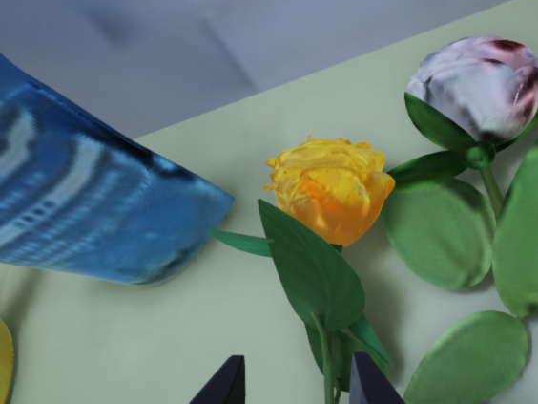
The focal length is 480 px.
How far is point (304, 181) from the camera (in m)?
0.17
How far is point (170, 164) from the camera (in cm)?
21.6
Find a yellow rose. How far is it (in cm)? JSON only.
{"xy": [319, 227], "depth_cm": 17.5}
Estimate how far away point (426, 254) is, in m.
0.18
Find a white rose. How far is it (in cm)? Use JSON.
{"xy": [496, 85], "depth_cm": 16.2}
